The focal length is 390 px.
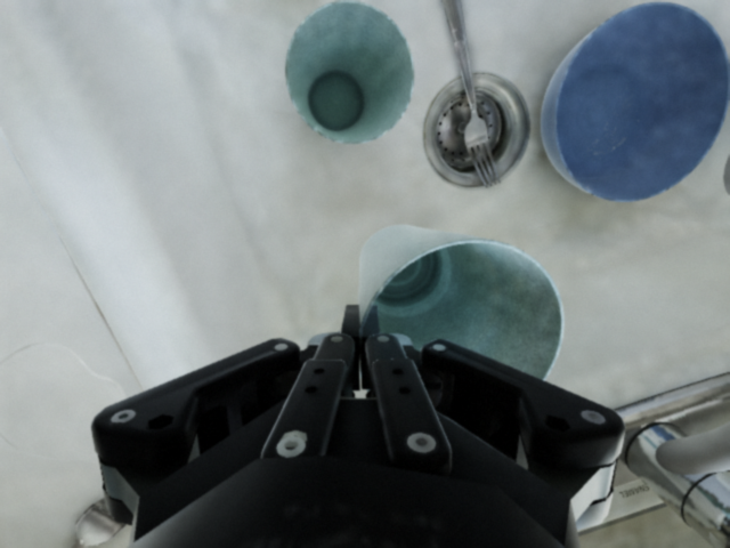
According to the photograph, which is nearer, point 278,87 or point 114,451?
point 114,451

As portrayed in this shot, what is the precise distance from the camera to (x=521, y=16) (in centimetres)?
38.5

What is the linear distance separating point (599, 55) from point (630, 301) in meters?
0.251

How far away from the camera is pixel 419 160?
415 mm

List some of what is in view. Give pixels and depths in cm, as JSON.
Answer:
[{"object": "teal cup", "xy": [341, 53], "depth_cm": 33.1}, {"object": "fork", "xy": [453, 15], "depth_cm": 37.2}, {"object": "faucet spout", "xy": [687, 460], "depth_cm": 21.2}, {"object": "blue bowl", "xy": [676, 93], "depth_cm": 39.9}]

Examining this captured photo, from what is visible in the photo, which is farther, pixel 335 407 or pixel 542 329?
pixel 542 329

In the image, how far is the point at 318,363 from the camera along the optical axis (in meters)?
0.107

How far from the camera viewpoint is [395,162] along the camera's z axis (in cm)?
41.1

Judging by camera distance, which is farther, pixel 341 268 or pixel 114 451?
pixel 341 268

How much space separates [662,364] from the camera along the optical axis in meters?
0.293

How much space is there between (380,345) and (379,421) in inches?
1.47

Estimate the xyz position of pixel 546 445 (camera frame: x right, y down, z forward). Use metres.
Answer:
(0.040, 0.038, 0.086)

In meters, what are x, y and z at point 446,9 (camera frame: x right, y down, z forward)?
(0.078, -0.252, 0.371)

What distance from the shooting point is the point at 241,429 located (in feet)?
0.299

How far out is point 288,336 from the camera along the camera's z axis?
1.305 ft

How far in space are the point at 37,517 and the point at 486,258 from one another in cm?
33.8

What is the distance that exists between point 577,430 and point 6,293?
0.284 meters

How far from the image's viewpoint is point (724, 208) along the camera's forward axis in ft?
1.383
